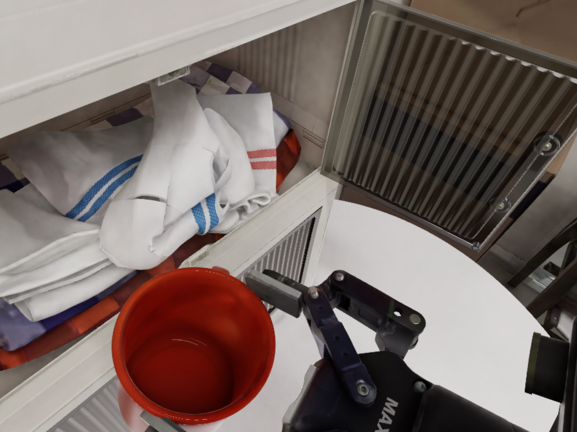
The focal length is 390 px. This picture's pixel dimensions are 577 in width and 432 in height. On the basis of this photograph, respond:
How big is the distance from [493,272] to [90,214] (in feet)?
5.73

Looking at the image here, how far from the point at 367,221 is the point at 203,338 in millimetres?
602

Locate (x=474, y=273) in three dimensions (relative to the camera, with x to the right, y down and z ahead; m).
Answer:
(0.370, 0.115, 0.781)

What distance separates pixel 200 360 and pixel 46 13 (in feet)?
0.76

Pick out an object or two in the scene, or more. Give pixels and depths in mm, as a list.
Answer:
- folded white cloth (97,284): 331 mm
- white towel (193,147): 333 mm

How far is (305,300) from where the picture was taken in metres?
0.22

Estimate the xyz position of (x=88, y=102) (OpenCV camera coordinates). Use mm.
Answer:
(-96, -55, 183)

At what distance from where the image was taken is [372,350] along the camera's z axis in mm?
658

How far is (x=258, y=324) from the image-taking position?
241 mm

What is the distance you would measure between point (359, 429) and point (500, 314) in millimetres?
662

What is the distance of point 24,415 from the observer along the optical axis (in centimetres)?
28.7

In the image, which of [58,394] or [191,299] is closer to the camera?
[191,299]

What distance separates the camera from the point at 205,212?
35.4 centimetres

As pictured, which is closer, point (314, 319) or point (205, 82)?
point (314, 319)

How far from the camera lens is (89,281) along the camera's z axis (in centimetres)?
33.0

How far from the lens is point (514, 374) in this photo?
65.7 cm

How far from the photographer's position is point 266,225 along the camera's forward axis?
418 millimetres

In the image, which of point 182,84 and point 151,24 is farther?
point 182,84
